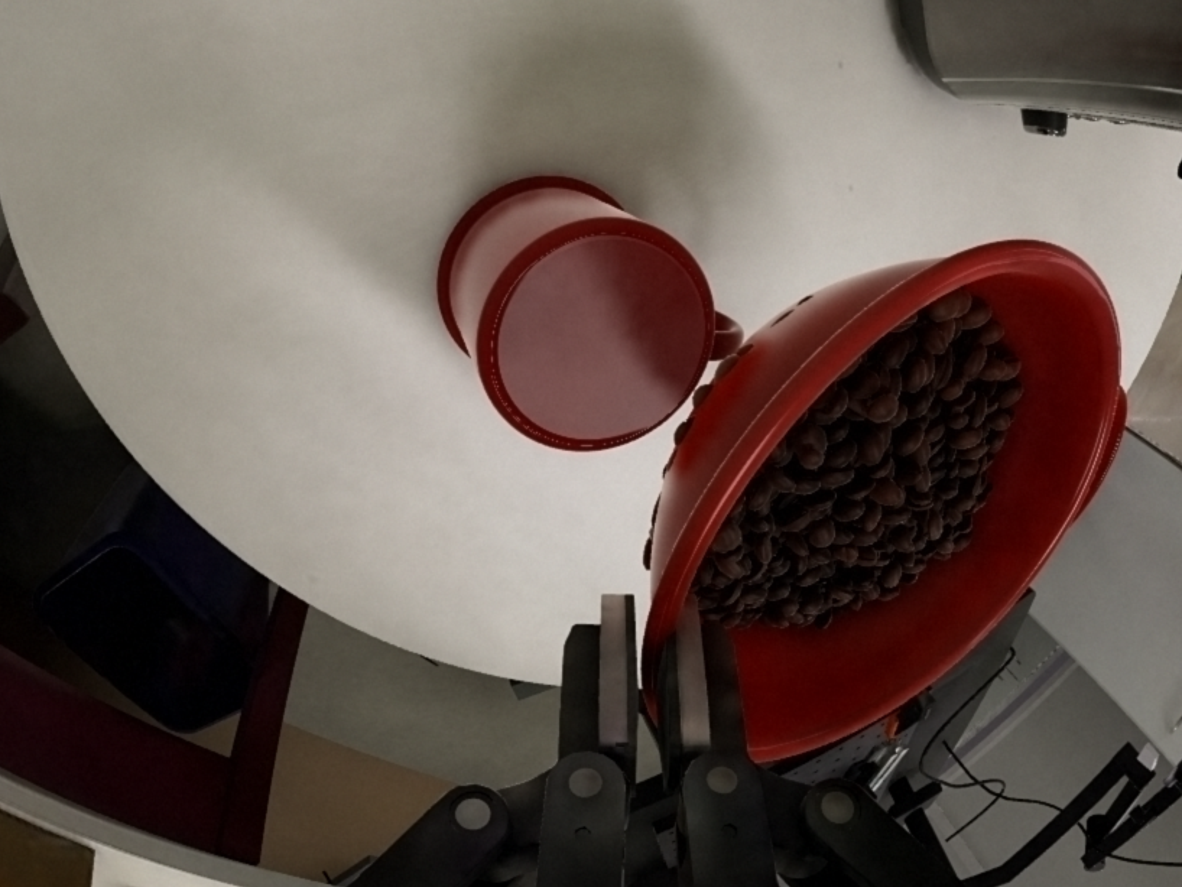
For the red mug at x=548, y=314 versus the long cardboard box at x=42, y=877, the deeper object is the long cardboard box.
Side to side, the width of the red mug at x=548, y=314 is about 7.3 centimeters.
